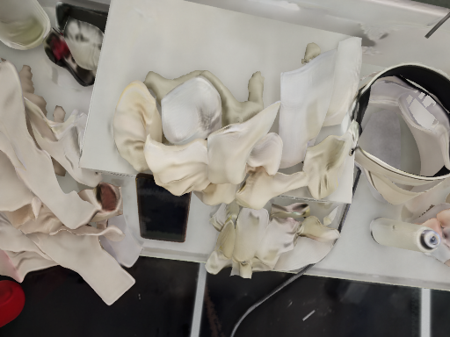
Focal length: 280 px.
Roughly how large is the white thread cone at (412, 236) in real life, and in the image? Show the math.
Physical span ≈ 11.9 cm
Edges: (369, 228), (440, 242)
Span in pixels = √((440 − 369)² + (242 − 228)²) = 72 px
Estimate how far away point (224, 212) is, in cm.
49.1
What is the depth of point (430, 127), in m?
0.470
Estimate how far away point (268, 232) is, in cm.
48.7
